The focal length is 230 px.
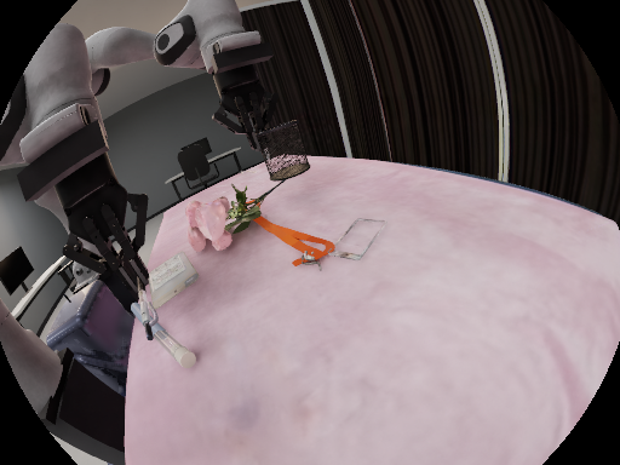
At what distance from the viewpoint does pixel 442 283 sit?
201 mm

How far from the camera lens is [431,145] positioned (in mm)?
696

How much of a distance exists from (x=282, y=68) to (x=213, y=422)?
1475 mm

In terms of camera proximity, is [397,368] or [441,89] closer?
[397,368]

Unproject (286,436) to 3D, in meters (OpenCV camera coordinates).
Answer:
(-0.017, 0.150, 0.118)

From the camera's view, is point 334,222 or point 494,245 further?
point 334,222

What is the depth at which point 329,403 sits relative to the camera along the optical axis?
136 millimetres

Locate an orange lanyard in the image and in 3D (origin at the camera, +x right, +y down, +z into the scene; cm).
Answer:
(315, 253), at (0.7, 2.8, 30.2)

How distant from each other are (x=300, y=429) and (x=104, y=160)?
0.991 ft

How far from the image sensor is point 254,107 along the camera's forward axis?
0.342 m

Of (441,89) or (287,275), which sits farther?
(441,89)

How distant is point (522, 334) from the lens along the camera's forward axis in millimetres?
117

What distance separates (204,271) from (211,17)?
0.437 meters

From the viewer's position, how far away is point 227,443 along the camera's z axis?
0.115m

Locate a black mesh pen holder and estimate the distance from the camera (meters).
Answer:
(306,167), 0.421 meters

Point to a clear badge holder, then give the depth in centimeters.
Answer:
[359,241], 30.8 centimeters

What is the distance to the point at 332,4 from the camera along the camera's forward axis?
714 mm

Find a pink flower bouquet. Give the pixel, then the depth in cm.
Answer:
(205, 223), 35.6 cm

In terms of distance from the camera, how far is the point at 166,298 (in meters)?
0.312

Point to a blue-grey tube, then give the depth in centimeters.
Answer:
[168, 344], 19.9 centimeters

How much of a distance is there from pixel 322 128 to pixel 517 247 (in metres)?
1.305

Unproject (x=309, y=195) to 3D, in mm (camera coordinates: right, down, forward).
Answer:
(-1, -87, 527)
